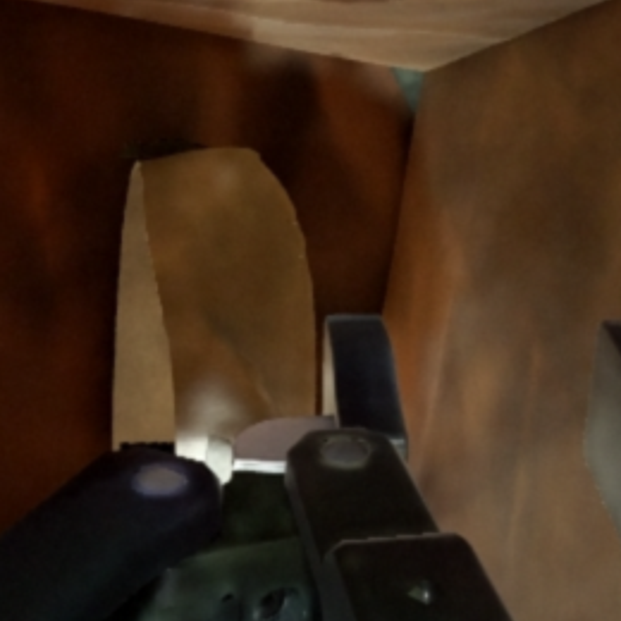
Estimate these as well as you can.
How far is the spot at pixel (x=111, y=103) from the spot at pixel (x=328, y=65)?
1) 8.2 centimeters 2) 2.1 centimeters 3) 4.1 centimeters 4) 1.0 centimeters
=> 1)
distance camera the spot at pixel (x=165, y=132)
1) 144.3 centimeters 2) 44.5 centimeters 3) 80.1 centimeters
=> 2)
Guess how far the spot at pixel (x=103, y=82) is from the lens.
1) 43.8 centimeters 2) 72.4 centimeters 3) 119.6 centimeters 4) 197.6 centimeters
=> 1)
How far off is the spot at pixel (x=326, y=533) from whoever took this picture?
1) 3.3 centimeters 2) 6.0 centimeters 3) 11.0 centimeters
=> 3)
